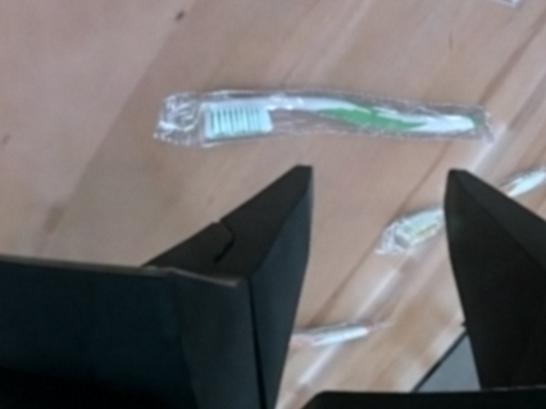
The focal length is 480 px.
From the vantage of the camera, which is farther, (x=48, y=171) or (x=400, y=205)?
(x=400, y=205)

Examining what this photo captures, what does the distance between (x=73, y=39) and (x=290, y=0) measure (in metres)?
0.09

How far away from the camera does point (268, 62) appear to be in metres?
0.20

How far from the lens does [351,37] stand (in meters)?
0.22

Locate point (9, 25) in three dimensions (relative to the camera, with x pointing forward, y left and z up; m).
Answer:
(0.148, 0.097, 0.063)

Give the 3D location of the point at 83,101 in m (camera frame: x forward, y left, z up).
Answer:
(0.177, 0.075, 0.040)

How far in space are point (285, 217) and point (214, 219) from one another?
6.47 inches

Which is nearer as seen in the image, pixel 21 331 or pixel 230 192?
pixel 21 331

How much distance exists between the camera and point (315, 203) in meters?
0.26

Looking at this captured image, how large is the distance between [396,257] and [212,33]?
0.694 feet

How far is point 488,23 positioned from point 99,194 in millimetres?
234

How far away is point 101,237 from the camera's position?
213 millimetres

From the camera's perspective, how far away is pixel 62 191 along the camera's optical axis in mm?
192

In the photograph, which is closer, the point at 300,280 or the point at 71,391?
the point at 71,391

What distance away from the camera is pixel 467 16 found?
240 mm

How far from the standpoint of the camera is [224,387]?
0.175 feet

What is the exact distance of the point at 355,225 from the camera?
29.0 centimetres
